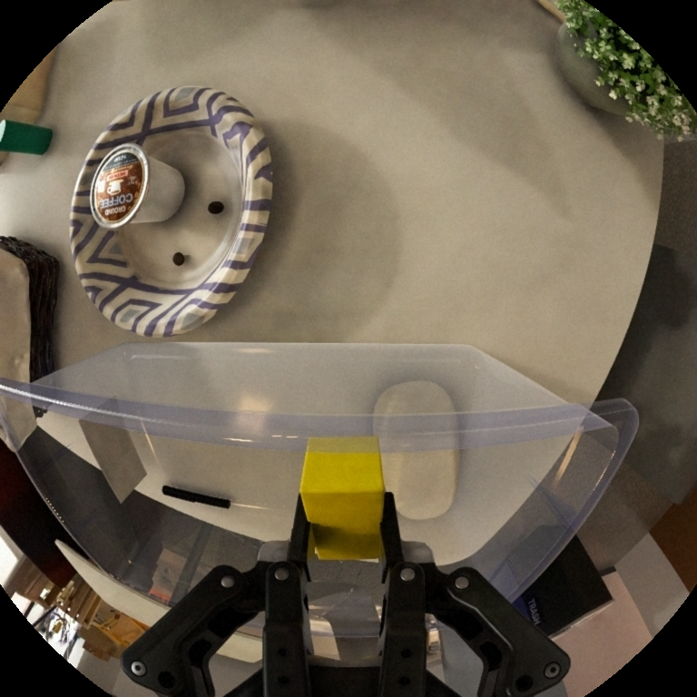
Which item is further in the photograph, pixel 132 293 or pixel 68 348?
pixel 68 348

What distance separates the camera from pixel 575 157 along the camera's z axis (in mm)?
131

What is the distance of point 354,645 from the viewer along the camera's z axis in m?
0.796

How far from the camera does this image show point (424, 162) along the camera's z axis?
143mm

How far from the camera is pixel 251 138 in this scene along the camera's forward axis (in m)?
0.108

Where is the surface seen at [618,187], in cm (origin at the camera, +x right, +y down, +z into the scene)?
(21.7, -12.9, 13.4)

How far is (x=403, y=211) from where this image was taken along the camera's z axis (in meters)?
0.153

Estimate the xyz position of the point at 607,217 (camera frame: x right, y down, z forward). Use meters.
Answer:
(0.201, -0.102, 0.144)

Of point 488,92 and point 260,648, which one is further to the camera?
point 260,648

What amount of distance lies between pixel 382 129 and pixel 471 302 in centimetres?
12.1

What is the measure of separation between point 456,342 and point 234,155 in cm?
17.7

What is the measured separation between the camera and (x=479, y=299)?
170 mm

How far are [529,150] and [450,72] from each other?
7.3 centimetres

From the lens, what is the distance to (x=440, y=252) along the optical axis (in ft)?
0.529

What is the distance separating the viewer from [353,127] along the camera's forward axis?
13.6 cm

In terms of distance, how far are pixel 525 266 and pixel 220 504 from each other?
314 millimetres

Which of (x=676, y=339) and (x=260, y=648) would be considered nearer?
(x=676, y=339)
